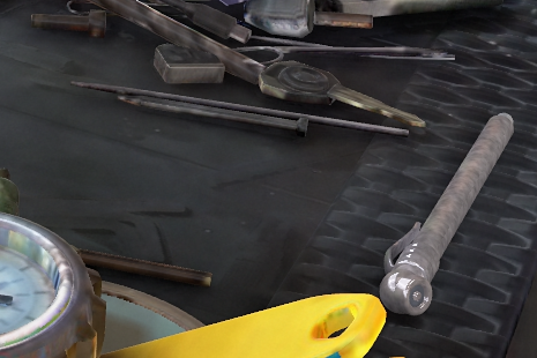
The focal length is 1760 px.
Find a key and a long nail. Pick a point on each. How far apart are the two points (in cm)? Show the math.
Key: pixel (274, 80), depth ≈ 63.9 cm
Long nail: pixel (289, 125), depth ≈ 61.2 cm
Offset in the image plane ≈ 1.6 cm
Depth offset = 63.9 − 61.2 = 2.7 cm
Straight-line distance = √(offset in the image plane² + depth offset²) = √(1.6² + 2.7²) = 3.1 cm
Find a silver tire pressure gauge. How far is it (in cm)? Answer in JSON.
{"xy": [401, 281], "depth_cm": 51.1}
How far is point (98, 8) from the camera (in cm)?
68.5
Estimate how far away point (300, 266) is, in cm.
53.5
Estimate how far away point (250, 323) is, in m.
0.36
